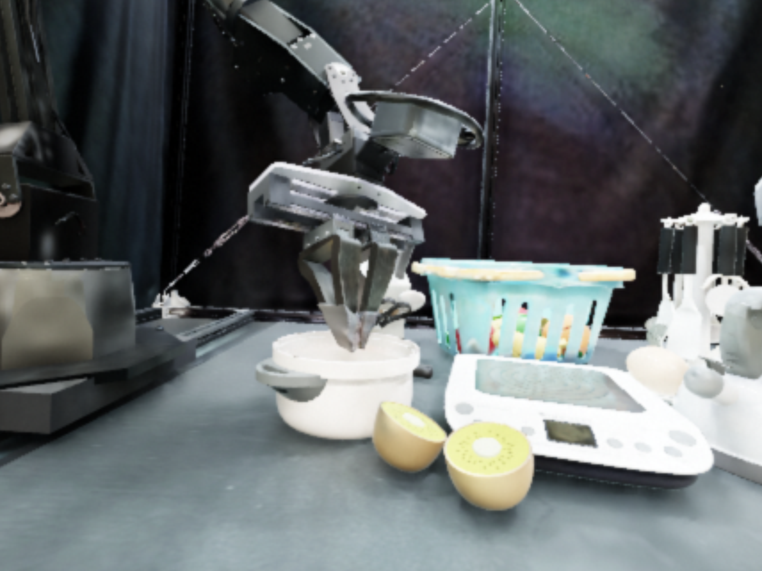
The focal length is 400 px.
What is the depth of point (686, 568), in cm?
17.4
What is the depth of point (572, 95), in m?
0.757
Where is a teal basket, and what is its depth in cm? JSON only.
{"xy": [472, 294], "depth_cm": 47.5}
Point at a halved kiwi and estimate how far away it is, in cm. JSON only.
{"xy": [396, 431], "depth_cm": 22.9}
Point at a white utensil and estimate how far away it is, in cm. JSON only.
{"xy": [716, 306], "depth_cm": 46.6}
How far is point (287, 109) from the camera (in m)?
0.774
